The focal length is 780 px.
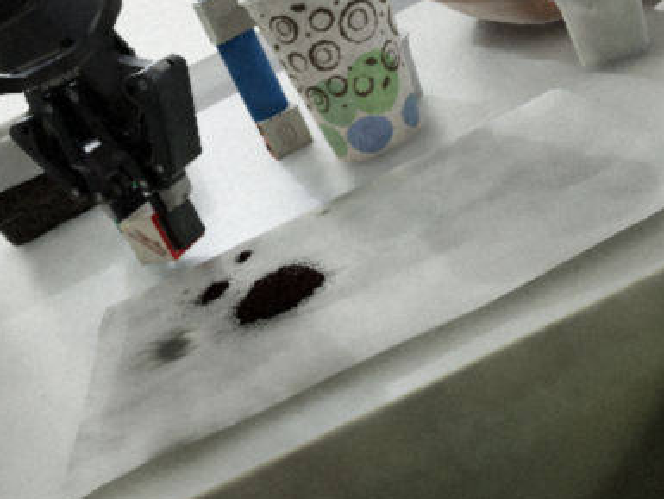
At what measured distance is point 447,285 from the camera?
303 millimetres

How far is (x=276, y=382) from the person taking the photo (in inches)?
11.48

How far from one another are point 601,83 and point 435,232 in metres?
0.148

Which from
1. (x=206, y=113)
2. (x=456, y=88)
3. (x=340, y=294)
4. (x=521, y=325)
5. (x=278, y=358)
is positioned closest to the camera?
(x=521, y=325)

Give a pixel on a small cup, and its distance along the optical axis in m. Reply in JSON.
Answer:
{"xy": [614, 23], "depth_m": 0.429}

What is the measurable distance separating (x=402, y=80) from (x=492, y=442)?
10.21 inches

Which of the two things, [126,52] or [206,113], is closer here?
[126,52]

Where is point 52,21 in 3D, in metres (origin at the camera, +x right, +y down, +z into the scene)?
(-0.136, -0.111, 0.377)

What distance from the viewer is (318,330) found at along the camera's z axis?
31.6cm

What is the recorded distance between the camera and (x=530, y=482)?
28.1 centimetres

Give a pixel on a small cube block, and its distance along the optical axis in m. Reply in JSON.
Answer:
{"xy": [149, 246], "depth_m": 0.445}

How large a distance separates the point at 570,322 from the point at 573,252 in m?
0.030

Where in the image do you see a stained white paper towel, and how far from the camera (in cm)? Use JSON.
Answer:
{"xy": [171, 368], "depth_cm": 34.3}

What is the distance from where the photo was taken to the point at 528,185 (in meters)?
0.349

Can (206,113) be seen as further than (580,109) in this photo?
Yes

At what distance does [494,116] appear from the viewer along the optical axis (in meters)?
0.451

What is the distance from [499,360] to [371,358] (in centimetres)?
4.9

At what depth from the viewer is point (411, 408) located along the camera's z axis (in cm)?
26.1

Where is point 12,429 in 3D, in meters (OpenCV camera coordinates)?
(-0.150, 0.084, 0.362)

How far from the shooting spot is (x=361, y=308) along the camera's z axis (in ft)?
1.041

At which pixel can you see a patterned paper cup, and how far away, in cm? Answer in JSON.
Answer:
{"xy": [335, 57], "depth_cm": 44.5}
